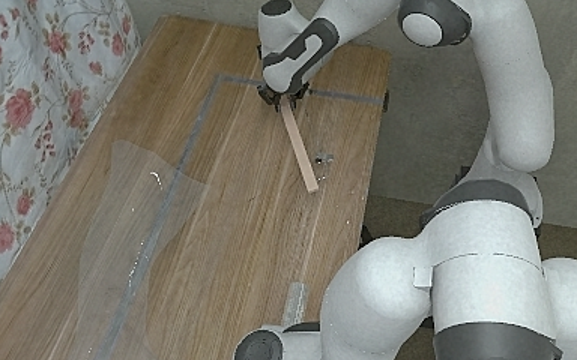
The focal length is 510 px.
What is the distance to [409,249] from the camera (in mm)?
521

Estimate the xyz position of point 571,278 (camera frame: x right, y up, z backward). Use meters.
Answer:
(0.288, -0.101, -0.484)

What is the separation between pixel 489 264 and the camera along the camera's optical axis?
0.450m

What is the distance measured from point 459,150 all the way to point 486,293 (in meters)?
1.540

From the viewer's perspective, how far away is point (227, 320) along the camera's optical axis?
1148mm

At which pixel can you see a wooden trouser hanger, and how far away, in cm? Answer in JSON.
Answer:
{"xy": [298, 138], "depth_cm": 133.8}

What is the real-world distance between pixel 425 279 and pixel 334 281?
0.388 ft

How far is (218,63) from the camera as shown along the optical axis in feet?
5.110

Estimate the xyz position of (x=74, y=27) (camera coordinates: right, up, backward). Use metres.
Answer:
(-0.514, 0.381, -1.357)

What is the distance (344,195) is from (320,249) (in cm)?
15.8

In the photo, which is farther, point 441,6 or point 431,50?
point 431,50

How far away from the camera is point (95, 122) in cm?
150.2

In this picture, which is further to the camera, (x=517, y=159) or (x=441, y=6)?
(x=517, y=159)

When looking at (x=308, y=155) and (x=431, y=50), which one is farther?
(x=431, y=50)

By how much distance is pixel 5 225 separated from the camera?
122.3 cm

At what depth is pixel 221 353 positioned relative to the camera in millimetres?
1112

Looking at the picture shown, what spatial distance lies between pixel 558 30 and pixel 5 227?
1.464m

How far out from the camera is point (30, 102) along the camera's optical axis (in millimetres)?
1251
